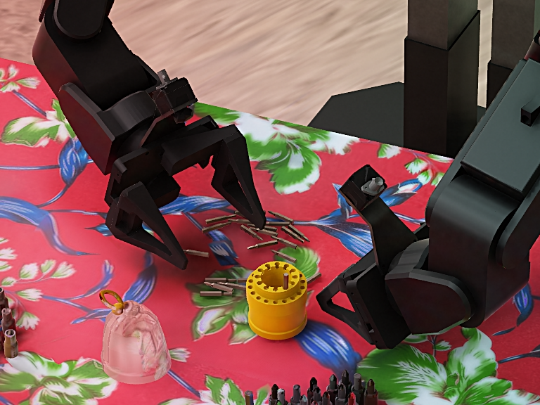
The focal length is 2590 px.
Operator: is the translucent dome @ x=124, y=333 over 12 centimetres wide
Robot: No
